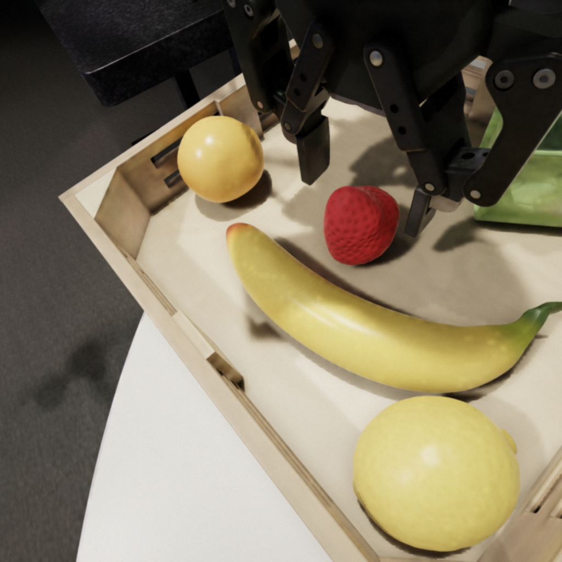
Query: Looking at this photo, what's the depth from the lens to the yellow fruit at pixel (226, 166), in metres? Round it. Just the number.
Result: 0.23
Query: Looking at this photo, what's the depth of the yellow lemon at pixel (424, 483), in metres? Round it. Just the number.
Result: 0.11
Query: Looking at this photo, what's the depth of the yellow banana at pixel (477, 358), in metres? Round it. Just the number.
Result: 0.15
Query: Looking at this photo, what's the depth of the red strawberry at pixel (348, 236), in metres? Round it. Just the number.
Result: 0.19
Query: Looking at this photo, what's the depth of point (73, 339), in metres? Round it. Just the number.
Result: 1.11
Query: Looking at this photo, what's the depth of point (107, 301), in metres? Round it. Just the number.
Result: 1.16
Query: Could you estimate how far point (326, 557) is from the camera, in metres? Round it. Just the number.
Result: 0.15
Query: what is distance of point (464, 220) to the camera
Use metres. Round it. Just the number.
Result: 0.22
